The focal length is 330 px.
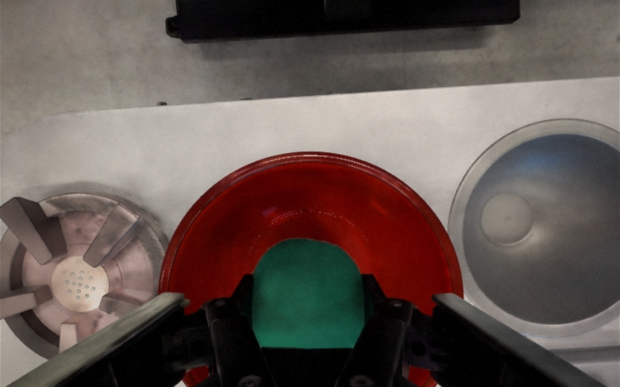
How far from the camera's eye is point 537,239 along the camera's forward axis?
11.98 inches

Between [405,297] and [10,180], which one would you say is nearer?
[405,297]

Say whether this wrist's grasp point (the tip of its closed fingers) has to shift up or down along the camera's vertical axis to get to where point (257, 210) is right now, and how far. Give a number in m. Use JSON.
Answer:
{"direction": "up", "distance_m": 0.041}

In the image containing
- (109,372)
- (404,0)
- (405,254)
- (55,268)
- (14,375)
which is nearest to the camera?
(109,372)

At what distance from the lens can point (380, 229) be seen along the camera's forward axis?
0.20 metres

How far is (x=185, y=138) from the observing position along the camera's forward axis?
24.0 centimetres

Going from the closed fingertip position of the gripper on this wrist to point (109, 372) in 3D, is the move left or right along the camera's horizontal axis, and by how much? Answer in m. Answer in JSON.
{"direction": "left", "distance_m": 0.051}

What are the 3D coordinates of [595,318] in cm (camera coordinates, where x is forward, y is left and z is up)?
(24.8, -21.7, -9.5)

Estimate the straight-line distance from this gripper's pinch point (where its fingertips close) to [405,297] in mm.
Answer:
67

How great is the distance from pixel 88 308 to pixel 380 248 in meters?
0.21

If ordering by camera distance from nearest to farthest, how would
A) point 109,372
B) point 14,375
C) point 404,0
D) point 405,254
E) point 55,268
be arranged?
point 109,372 → point 405,254 → point 55,268 → point 14,375 → point 404,0

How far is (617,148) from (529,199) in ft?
0.26

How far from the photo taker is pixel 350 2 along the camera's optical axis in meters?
0.54

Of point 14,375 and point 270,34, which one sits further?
point 270,34

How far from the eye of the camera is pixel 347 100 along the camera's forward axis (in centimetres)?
23.7

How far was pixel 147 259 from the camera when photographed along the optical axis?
0.796 feet

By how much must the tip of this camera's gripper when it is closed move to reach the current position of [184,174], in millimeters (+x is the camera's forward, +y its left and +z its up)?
(64, 92, 66)

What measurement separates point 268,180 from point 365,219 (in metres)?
0.07

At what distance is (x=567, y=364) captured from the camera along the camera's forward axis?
0.08 m

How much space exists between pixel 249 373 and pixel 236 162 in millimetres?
180

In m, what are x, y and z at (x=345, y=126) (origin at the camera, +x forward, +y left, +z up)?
(0.238, -0.026, 0.049)

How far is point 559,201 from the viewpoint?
0.29 meters

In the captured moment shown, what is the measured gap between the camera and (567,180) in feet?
0.93

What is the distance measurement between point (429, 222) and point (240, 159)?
0.14m

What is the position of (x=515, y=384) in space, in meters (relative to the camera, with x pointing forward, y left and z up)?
(0.080, -0.050, -0.047)

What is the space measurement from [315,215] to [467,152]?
123 mm
